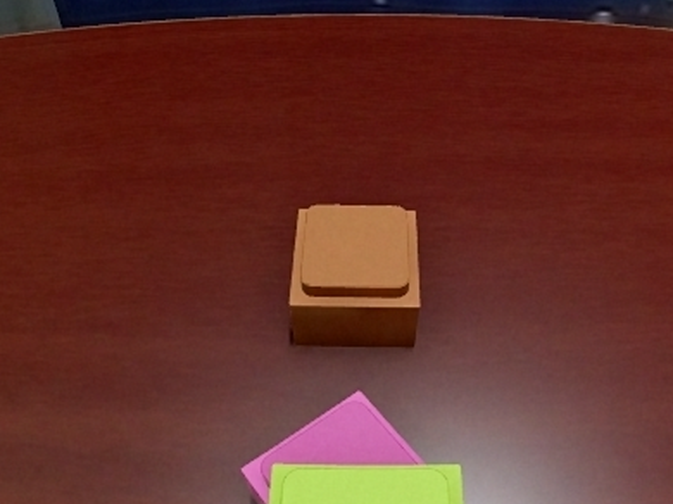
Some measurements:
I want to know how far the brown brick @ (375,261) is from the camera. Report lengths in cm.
16.1

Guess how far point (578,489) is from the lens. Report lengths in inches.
5.7

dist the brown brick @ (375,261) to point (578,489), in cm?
7.5

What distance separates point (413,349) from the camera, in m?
0.172

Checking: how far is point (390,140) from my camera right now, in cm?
22.4

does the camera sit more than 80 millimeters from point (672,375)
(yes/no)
Yes

